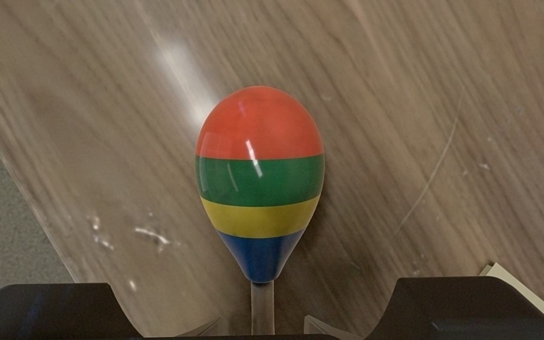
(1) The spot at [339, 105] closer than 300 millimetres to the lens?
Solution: yes
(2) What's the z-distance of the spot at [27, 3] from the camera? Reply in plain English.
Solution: Looking through the camera, the spot at [27, 3] is about 150 millimetres away.
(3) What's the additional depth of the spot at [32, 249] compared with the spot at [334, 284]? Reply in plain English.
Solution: With the spot at [334, 284] set to zero depth, the spot at [32, 249] sits at 855 millimetres.
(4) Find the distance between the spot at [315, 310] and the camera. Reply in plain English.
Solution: Measured from the camera, the spot at [315, 310] is 159 millimetres away.
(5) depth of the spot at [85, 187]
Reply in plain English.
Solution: The camera is separated from the spot at [85, 187] by 154 millimetres.
